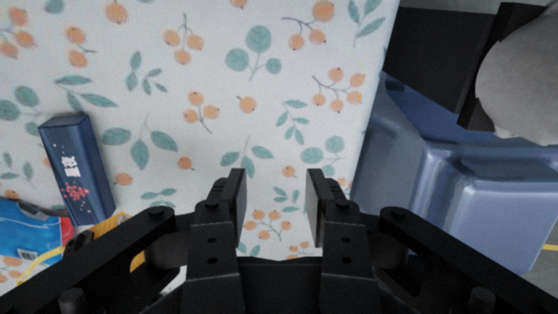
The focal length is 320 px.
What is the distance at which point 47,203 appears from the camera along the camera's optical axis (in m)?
0.515

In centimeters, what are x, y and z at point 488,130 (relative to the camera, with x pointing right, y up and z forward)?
(31.1, 3.9, 47.8)

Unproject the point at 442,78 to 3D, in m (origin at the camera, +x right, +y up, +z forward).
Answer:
(0.267, 0.129, 0.528)

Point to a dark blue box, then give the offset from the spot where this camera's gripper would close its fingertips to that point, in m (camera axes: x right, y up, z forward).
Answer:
[85,168], offset (-0.267, 0.000, 0.289)

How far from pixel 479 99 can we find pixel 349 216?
443 mm

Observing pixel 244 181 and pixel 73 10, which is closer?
pixel 244 181

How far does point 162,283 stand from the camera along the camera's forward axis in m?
0.109

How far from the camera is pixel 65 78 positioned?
431 mm

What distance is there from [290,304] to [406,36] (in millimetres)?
700

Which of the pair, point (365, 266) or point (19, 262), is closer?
point (365, 266)

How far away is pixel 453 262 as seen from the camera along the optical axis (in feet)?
0.287

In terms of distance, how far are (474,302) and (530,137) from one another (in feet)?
1.449

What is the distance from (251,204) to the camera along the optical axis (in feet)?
1.776

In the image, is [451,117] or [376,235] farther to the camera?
[451,117]

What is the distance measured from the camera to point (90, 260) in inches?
3.40

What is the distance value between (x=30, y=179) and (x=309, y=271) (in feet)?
1.851

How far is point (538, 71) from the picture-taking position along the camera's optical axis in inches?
14.45

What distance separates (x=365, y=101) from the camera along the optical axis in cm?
47.1
